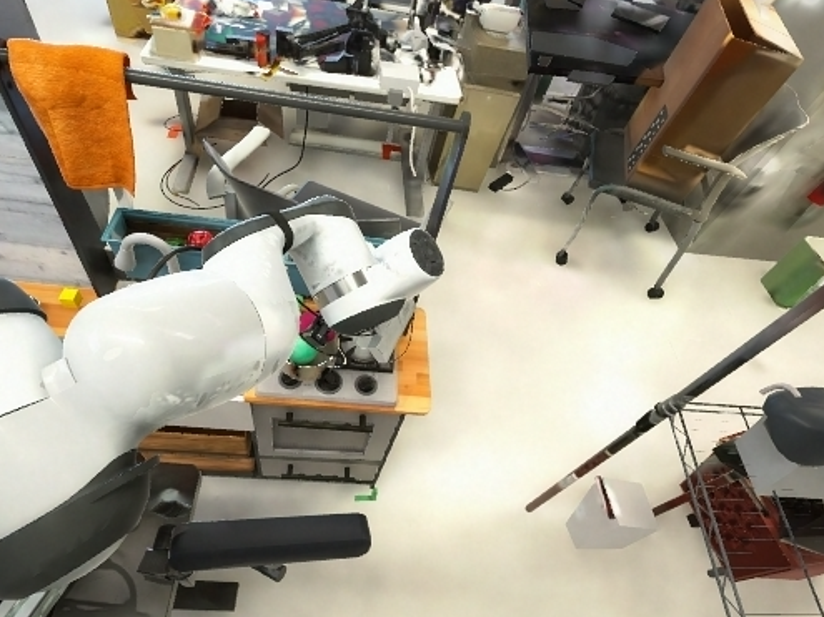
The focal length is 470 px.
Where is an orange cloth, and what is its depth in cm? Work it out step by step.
Pixel: (87, 158)
Edges: (70, 187), (72, 45)
Size in the image = sqrt((72 - 70)^2 + (187 - 45)^2) = 142 px
True size: about 22.2 cm
Distance from the camera = focal length * true size / size in the image = 470 * 22.2 / 142 = 73.5 cm
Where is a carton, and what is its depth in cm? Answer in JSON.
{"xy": [748, 50], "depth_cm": 143.7}
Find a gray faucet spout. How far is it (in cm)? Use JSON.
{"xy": [125, 250], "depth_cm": 89.7}
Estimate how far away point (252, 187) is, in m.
0.98
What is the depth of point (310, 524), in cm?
42.5
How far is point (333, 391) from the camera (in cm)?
97.5
